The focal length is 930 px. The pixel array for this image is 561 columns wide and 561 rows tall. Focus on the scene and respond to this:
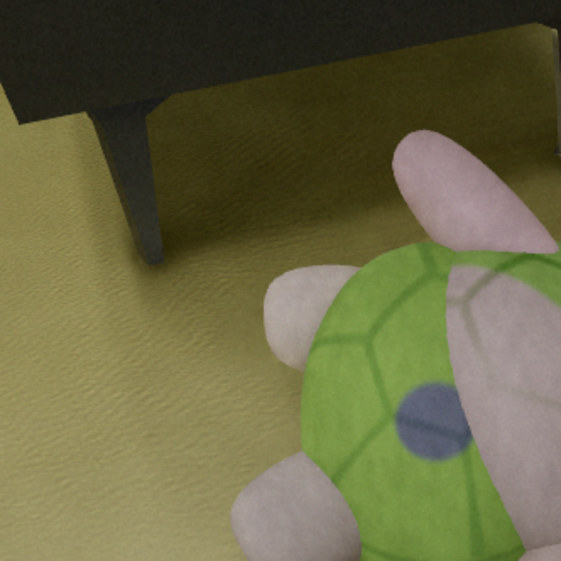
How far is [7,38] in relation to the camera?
0.394 m

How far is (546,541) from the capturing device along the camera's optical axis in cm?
34.2

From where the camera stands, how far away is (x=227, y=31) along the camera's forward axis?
41.1 cm

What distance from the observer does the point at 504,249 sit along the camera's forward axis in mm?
379

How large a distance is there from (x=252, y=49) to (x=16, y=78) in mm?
98

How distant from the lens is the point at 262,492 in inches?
14.35

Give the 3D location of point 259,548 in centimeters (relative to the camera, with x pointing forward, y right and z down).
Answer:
(35.3, -0.8, 10.3)

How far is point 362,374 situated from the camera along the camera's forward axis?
14.32 inches

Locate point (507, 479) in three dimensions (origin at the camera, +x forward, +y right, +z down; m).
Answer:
(0.339, 0.086, 0.075)

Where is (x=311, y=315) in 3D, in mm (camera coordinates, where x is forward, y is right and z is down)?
(399, 14, 15)

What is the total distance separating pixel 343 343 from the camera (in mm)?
375

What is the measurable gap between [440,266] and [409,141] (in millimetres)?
63

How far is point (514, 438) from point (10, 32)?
0.826 feet

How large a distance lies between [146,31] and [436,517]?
0.755 ft

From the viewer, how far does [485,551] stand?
1.123ft

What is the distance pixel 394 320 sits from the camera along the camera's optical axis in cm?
36.9
